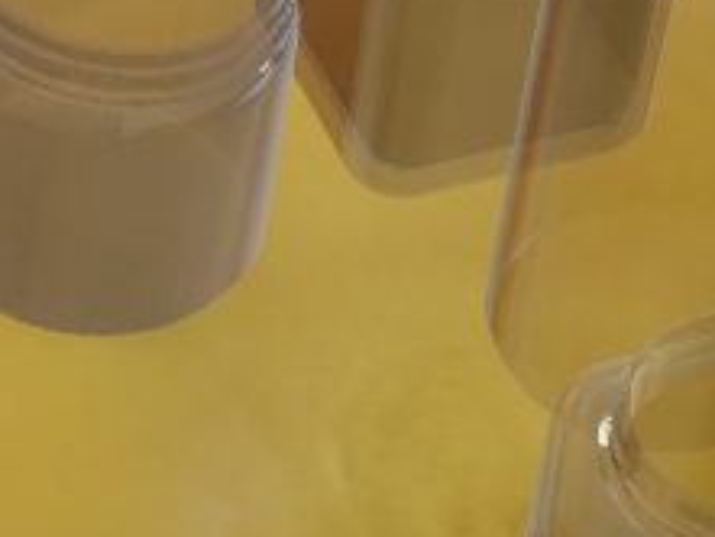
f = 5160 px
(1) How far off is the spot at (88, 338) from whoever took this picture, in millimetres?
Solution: 1099 mm
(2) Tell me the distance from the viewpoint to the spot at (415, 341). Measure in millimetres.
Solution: 1108 mm
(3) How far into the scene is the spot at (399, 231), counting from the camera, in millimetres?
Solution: 1131 mm
